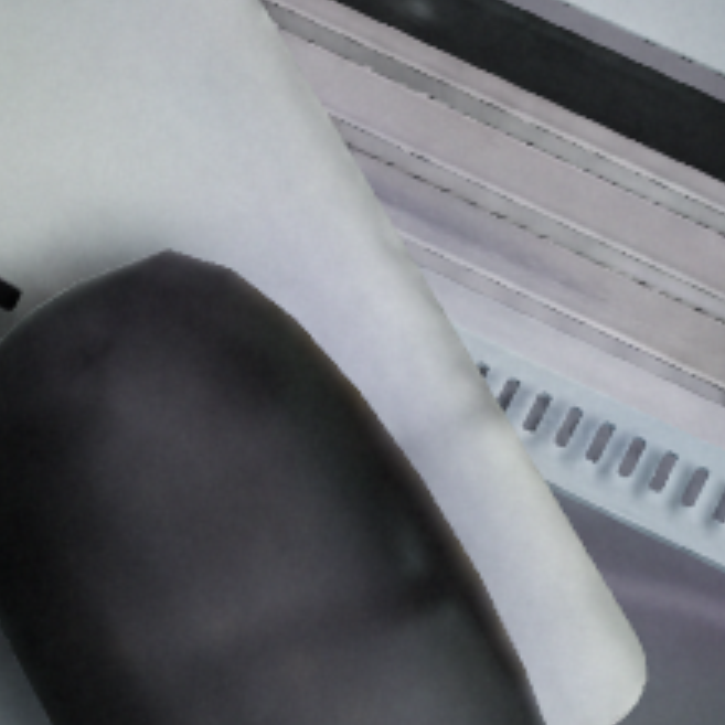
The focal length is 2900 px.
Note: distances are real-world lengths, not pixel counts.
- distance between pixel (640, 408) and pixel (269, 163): 44.8cm
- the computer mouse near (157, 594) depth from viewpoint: 34.9cm
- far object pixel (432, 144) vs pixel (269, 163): Pixel (432, 144)
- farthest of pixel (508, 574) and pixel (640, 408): Pixel (640, 408)
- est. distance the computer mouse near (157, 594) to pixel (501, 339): 50.2cm
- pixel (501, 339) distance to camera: 84.6cm
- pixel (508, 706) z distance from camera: 37.1cm
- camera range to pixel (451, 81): 89.7cm
